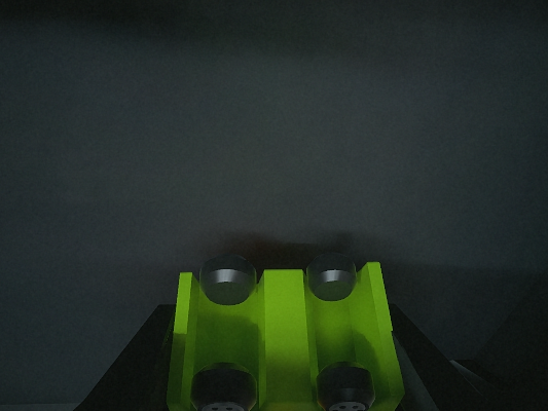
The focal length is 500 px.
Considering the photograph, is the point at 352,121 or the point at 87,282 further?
the point at 87,282

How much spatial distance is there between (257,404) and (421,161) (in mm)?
56

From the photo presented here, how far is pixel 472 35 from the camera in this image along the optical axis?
0.264 ft

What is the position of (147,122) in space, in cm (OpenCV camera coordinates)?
(-2.3, -1.5, 9.0)

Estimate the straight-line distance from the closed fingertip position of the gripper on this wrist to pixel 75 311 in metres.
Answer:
0.065

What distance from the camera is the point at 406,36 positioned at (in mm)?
80

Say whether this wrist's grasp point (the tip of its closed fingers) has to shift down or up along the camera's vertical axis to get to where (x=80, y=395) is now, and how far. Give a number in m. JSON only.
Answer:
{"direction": "down", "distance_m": 0.046}

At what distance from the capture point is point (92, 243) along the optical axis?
11.6 cm

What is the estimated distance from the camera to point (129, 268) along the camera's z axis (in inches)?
4.92

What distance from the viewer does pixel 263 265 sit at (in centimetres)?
12.7

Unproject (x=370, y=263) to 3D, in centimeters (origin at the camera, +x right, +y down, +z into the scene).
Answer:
(1.9, 1.2, 10.1)

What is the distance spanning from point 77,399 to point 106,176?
0.420 feet

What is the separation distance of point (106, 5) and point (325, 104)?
3.9cm

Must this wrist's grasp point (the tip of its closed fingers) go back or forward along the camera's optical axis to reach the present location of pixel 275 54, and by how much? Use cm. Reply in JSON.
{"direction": "back", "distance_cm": 2.7}

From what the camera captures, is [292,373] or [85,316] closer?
[292,373]

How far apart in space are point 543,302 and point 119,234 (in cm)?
11.5

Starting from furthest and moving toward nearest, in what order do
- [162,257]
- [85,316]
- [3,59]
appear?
[85,316] > [162,257] > [3,59]

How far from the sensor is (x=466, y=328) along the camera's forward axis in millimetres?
158

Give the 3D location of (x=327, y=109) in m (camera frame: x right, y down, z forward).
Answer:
(0.010, -0.017, 0.090)

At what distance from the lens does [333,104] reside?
8.9 centimetres

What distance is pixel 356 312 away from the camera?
0.329 feet

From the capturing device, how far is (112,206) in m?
0.107

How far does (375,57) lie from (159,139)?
41mm

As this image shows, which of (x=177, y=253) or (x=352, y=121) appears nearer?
(x=352, y=121)

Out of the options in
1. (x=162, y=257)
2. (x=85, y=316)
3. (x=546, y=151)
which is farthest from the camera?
(x=85, y=316)

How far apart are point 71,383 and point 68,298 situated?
0.202 feet

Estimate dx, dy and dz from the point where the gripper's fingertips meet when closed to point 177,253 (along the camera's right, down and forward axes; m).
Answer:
(-0.024, -0.014, 0.013)
